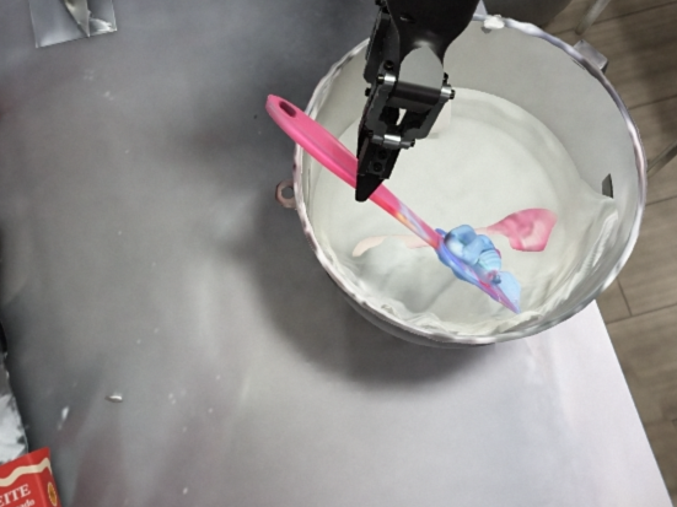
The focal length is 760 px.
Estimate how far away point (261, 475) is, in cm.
67.4
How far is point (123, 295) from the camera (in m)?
0.718
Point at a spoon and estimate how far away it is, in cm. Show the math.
Position in the image: (525, 238)
Endpoints: (515, 212), (515, 249)
Size in the image = 249 - 212 = 37 px
True size ≈ 3.2 cm
Depth = focal length * true size / size in the image = 760 * 3.2 / 37 = 65.7 cm
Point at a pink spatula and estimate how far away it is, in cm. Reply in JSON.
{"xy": [460, 253], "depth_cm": 53.5}
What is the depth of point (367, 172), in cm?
46.8
